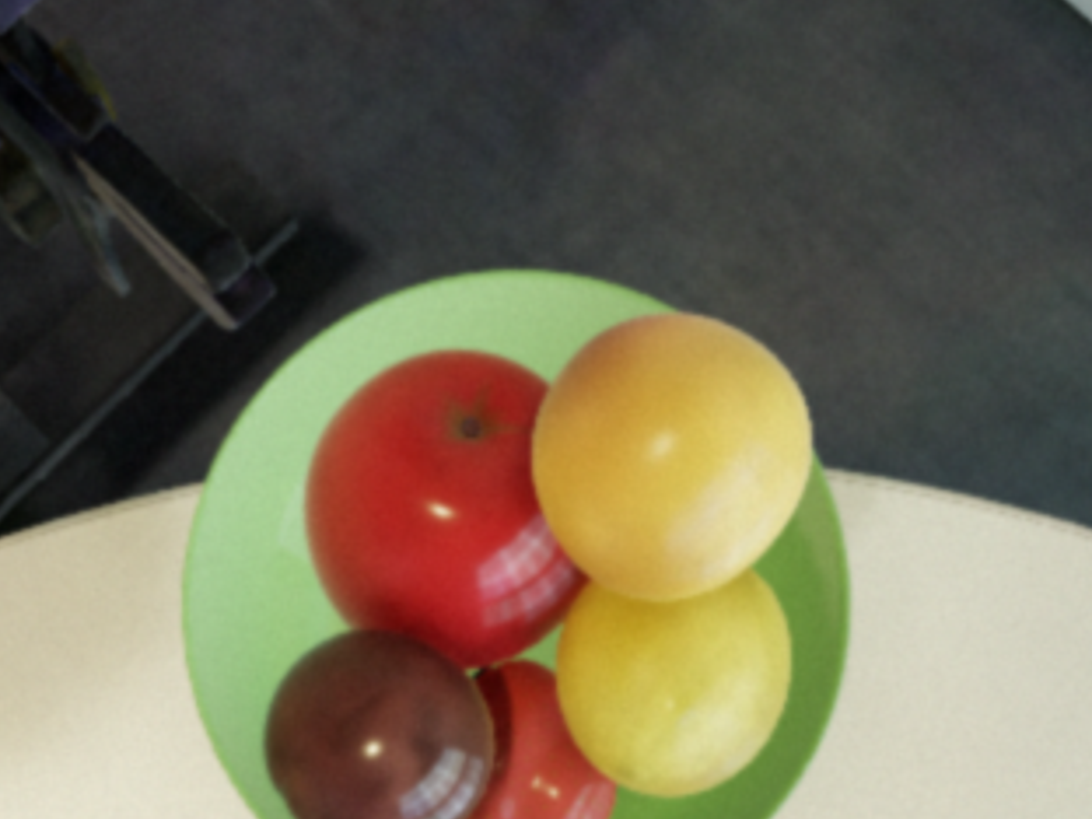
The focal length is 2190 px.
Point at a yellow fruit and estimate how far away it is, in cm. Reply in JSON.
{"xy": [722, 701], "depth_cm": 49.3}
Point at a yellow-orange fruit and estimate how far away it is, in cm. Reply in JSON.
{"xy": [631, 418], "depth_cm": 46.3}
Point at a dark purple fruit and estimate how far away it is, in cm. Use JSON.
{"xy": [393, 729], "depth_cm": 49.2}
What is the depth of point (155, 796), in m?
0.59
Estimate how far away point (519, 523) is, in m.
0.50
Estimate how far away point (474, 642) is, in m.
0.52
